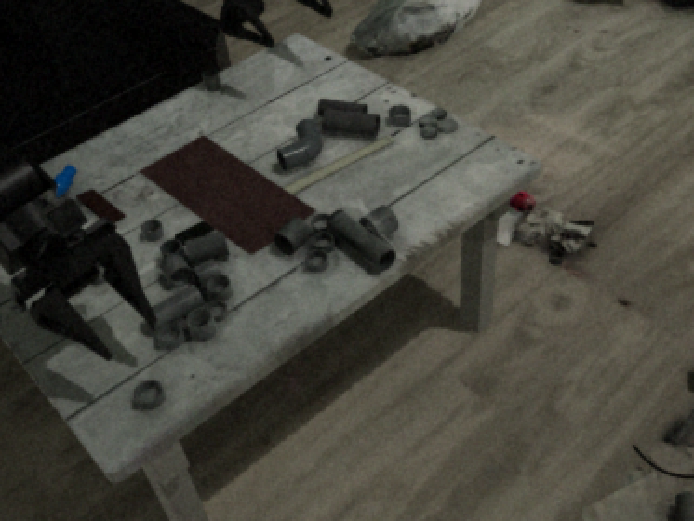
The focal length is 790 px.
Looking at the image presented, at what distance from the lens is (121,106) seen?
3.993 ft

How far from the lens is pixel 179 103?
1.111 metres

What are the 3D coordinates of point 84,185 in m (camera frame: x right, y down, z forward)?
(-0.328, -0.095, 0.997)

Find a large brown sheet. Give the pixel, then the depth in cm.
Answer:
[261, 213], 92.7 cm

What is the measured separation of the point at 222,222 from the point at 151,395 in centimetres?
24.3

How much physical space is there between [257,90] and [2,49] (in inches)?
20.16

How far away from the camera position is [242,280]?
85.5 centimetres

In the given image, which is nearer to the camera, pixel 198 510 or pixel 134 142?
pixel 198 510

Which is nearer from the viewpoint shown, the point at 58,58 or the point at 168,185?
the point at 168,185

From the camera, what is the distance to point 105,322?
0.828m

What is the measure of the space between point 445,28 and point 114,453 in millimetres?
1235

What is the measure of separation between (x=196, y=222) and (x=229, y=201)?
48mm

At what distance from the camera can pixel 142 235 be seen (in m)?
0.920

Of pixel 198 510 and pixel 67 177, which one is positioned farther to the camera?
pixel 67 177

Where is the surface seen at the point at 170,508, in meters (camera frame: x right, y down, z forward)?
(-0.181, 0.254, 0.815)

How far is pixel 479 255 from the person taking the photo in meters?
1.032

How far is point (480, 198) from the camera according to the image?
0.916 metres

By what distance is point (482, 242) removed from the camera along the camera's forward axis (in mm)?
1010
